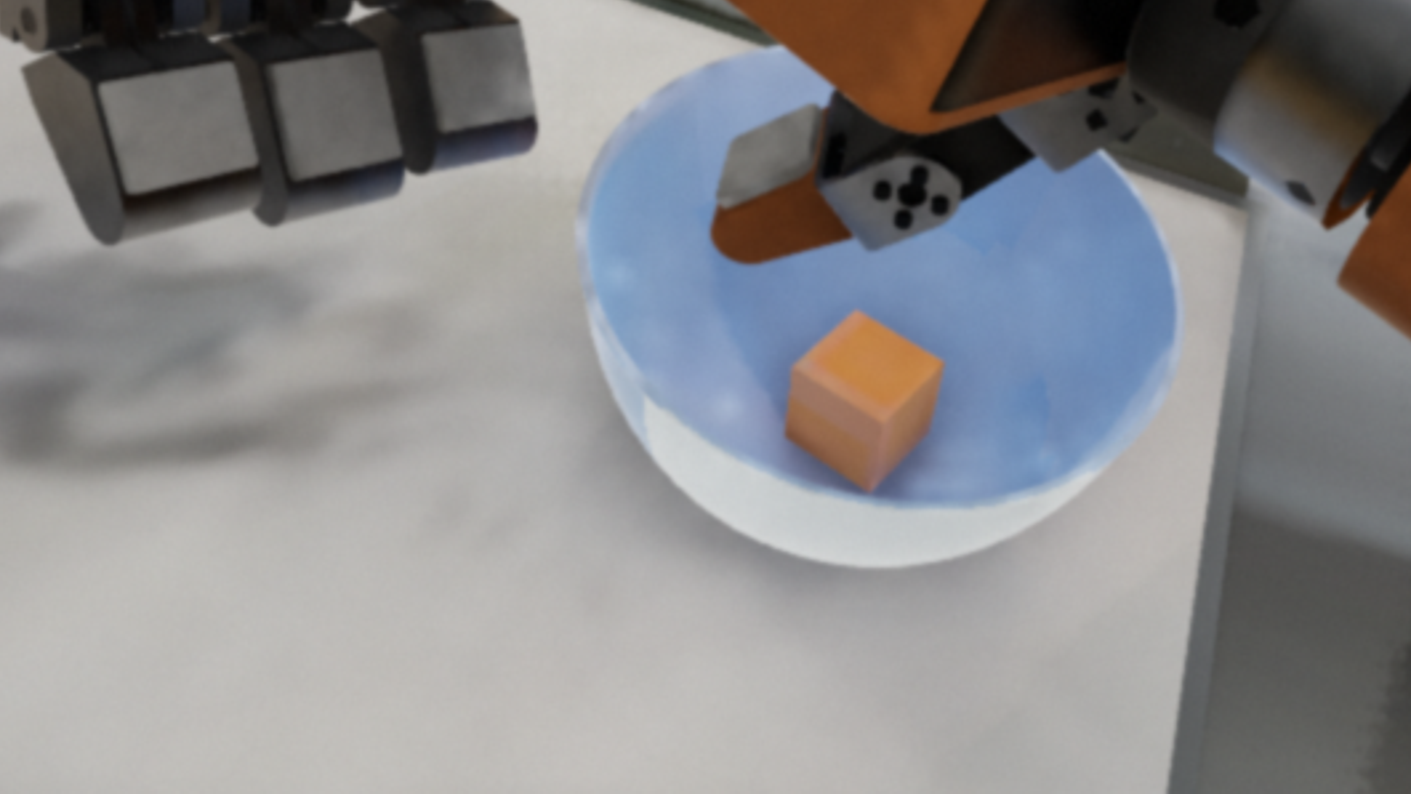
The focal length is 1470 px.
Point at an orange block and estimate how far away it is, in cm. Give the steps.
Position in the image: (887, 377)
Edge pixels: (820, 460), (902, 335)
Apparent size = sqrt((902 - 820)^2 + (460 - 335)^2) = 149 px
Actual size: about 4.0 cm
Depth = focal length * actual size / apparent size = 1470 * 4.0 / 149 = 39.5 cm
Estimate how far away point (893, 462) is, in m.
0.39
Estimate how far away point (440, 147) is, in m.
0.32
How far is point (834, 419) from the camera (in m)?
0.38
